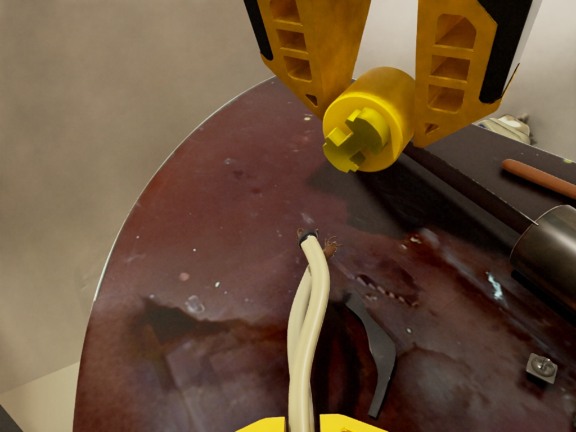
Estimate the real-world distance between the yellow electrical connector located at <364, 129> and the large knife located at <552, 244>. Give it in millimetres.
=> I'd say 74 mm.
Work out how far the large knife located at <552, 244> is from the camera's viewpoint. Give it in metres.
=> 0.141 m or so.
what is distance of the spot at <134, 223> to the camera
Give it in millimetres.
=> 185 mm, roughly.
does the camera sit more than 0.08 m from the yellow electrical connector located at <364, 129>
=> yes
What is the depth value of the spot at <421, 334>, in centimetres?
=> Approximately 14.2 cm.
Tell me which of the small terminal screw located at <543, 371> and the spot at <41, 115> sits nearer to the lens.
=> Pretty sure it's the small terminal screw located at <543, 371>.
